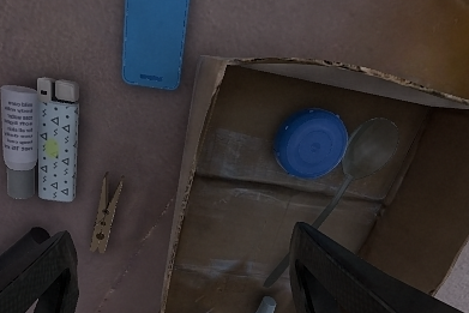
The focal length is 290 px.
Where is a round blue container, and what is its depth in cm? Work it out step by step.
Position in the image: (311, 130)
Endpoints: (291, 114), (329, 171)
Size in pixels = √((329 − 291)² + (171 − 114)²) = 69 px
Real size ≈ 4.9 cm
Depth = focal length × real size / size in pixels = 290 × 4.9 / 69 = 20.6 cm
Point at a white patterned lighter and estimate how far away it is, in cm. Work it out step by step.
Position in the image: (62, 110)
Endpoints: (58, 80), (58, 201)
Size in pixels = 201 − 80 = 121 px
Real size ≈ 8.2 cm
Depth = focal length × real size / size in pixels = 290 × 8.2 / 121 = 19.7 cm
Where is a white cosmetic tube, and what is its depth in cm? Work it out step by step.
Position in the image: (16, 128)
Endpoints: (18, 86), (22, 170)
Size in pixels = √((22 − 18)² + (170 − 86)²) = 84 px
Real size ≈ 5.2 cm
Depth = focal length × real size / size in pixels = 290 × 5.2 / 84 = 18.0 cm
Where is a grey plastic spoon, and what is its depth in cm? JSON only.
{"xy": [359, 155], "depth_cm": 21.9}
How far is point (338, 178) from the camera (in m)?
0.23
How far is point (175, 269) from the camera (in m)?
0.25
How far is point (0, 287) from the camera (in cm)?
6.5
